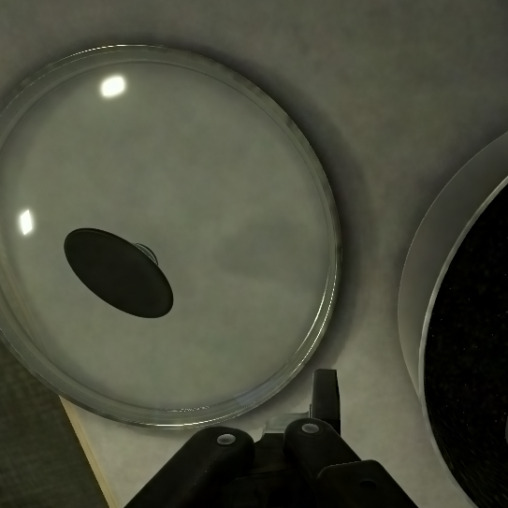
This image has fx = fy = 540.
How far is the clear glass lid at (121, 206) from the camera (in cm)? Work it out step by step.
True span ~ 23.2 cm
Edges: (9, 94), (293, 378)
Apparent span = sqrt((293 - 9)**2 + (378 - 94)**2) = 402 px
Distance = focal length * true span / apparent span = 540 * 23.2 / 402 = 31.2 cm
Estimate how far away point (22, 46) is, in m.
0.309
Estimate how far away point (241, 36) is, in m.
0.300
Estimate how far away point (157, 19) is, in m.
0.300
